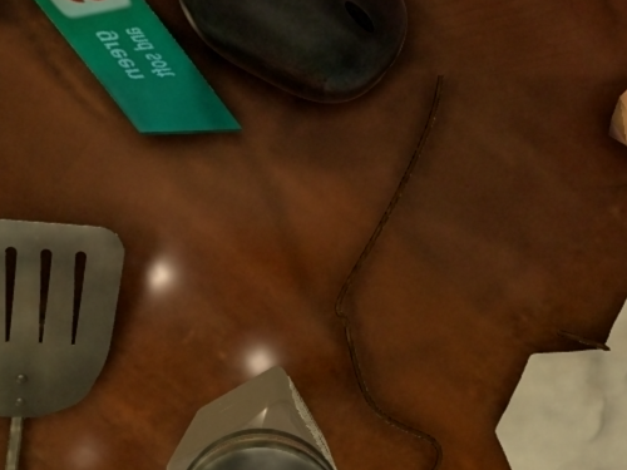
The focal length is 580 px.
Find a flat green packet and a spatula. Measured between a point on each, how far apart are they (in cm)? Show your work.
Flat green packet: pixel (152, 54), depth ≈ 23.3 cm
Spatula: pixel (18, 392), depth ≈ 24.5 cm
Gap in the image plane ≈ 14.9 cm
Depth gap = 24.5 − 23.3 = 1.2 cm
Straight-line distance = √(gap in the image plane² + depth gap²) = √(14.9² + 1.2²) = 14.9 cm
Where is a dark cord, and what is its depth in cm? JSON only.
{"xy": [386, 213], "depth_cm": 24.6}
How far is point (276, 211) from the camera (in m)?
0.249
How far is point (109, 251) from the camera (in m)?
0.223
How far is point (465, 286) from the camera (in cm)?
25.1
